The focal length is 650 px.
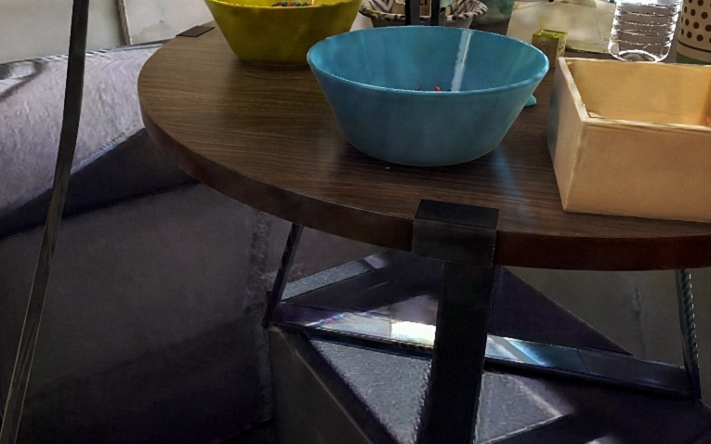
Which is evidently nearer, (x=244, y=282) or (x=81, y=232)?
(x=244, y=282)

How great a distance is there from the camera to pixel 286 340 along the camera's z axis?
40.14 inches

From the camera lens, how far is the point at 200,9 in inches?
84.13

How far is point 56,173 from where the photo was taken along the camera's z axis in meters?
0.214

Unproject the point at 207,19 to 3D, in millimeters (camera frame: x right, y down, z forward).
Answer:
(-493, -675, 2165)

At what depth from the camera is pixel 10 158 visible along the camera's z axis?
63.68 inches

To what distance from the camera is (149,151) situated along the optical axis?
5.895 ft

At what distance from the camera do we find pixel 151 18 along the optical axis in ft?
6.752

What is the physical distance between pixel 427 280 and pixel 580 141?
705mm

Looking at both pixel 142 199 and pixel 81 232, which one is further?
pixel 142 199

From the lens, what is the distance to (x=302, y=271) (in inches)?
60.29

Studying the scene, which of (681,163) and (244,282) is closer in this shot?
(681,163)

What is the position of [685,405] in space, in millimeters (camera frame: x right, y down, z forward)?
(426, 237, 838)

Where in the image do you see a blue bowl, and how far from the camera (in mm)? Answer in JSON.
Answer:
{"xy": [466, 64], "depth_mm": 545}

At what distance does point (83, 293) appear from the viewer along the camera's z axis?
1.441 m

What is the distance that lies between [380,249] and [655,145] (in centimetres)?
126.1

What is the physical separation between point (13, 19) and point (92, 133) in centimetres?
45.7

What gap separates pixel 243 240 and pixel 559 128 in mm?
1248
